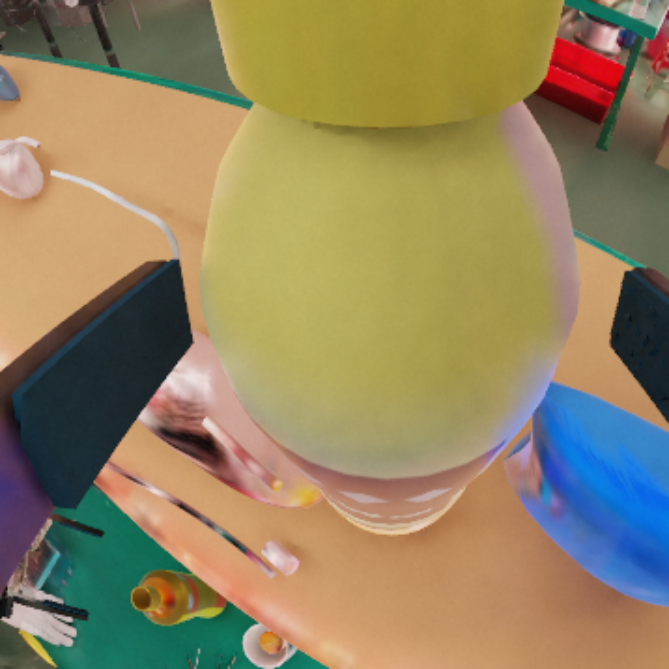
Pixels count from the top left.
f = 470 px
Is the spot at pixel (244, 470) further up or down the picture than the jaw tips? down
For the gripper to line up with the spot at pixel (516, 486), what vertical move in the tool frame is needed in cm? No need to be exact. 9 down
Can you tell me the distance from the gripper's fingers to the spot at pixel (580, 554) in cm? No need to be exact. 12
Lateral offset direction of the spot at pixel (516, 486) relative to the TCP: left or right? right
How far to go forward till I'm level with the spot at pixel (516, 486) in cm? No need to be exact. 3
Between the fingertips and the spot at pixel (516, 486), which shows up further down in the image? the spot at pixel (516, 486)
